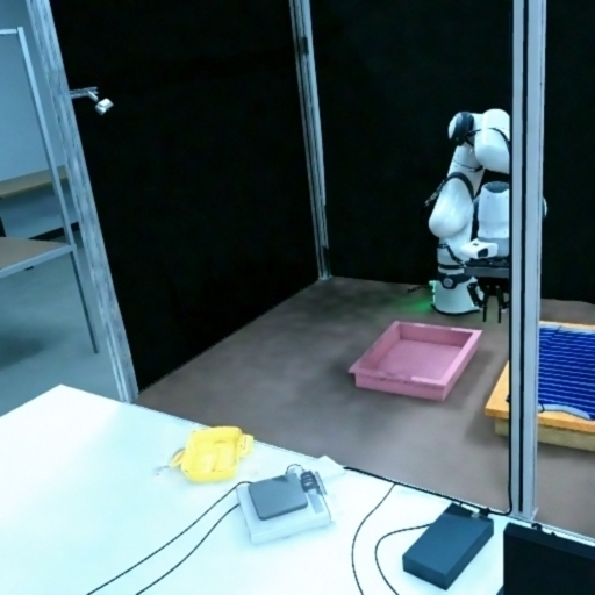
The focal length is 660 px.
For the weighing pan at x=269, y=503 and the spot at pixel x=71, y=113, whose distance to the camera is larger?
the spot at pixel x=71, y=113
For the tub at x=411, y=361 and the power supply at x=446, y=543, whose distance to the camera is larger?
the tub
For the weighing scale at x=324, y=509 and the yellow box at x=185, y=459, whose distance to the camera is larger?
the yellow box
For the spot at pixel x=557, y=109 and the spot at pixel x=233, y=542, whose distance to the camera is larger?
the spot at pixel x=557, y=109
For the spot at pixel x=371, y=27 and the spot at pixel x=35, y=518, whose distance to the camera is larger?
the spot at pixel x=371, y=27
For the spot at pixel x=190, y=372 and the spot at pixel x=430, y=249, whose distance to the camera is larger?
the spot at pixel x=430, y=249
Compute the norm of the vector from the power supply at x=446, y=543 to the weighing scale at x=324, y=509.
around 0.27 metres
